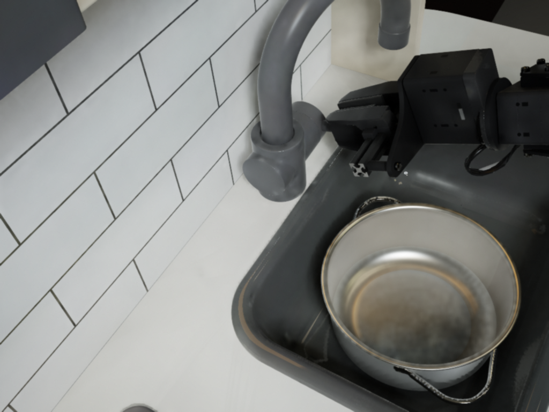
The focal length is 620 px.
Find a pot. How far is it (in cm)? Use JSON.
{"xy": [405, 301], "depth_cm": 43.0}
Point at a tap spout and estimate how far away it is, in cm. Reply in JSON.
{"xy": [280, 107], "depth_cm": 36.4}
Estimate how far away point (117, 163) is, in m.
0.311
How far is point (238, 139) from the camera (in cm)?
41.4
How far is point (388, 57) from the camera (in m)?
0.471
